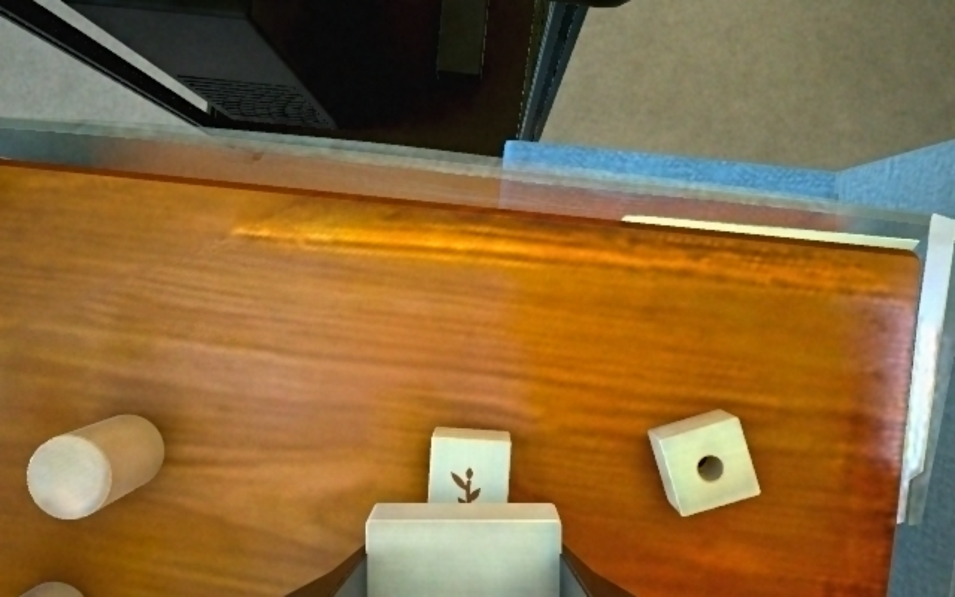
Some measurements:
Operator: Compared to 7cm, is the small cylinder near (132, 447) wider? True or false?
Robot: False
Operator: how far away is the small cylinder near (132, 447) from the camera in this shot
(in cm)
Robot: Somewhere near 19.3cm.
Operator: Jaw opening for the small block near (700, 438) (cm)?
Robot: Approximately 3.2cm.
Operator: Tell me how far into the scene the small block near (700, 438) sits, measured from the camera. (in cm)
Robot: It's roughly 19.3cm from the lens.
